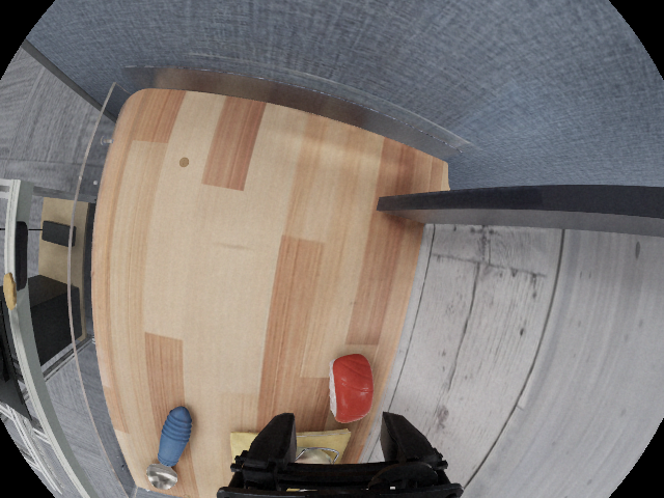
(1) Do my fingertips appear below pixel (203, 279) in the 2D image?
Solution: Yes
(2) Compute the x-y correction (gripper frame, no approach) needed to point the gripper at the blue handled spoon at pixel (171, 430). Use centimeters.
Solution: Left by 12.9 cm, down by 3.2 cm
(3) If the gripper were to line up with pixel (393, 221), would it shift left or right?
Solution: Right
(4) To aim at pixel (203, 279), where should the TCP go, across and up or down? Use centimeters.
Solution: Left by 8.8 cm, up by 8.9 cm
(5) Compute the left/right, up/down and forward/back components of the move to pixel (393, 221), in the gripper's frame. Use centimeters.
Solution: Right by 4.3 cm, up by 13.4 cm, forward by 4.9 cm
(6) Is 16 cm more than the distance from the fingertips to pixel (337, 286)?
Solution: Yes
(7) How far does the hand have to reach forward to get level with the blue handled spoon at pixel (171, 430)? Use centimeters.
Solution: 1.3 cm
